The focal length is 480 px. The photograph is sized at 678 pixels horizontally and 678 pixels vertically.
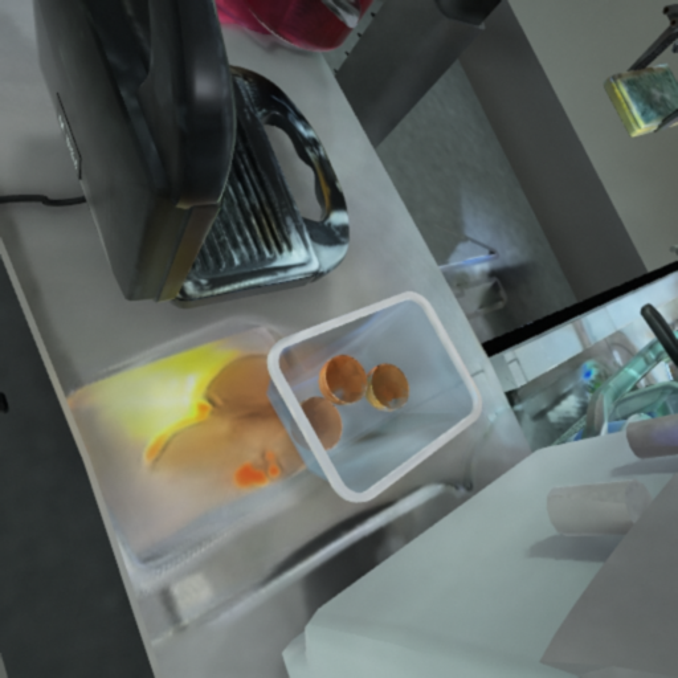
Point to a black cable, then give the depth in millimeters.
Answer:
(25, 197), 341 millimeters

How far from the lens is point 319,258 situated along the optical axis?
41.6cm

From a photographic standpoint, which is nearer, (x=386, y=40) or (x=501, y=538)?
(x=501, y=538)

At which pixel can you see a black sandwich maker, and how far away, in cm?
(220, 187), 21.4 cm

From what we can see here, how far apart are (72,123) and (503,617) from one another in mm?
343

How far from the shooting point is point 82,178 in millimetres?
298

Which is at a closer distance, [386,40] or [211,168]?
[211,168]

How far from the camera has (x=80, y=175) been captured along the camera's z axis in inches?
11.78

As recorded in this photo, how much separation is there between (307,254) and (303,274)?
2.1 cm

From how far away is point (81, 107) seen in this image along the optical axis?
0.829 ft

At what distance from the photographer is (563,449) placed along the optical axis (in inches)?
16.51

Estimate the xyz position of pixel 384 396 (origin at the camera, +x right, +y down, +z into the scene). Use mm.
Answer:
(44, 55, 457)

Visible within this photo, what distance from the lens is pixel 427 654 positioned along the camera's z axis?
0.20m

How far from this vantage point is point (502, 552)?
263 mm

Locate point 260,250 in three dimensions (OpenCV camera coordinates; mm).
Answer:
(-64, -71, 385)

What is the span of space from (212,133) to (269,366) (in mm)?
163

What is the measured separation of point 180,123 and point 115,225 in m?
0.10

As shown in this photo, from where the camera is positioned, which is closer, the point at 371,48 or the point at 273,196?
the point at 273,196

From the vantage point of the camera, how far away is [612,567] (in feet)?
0.61
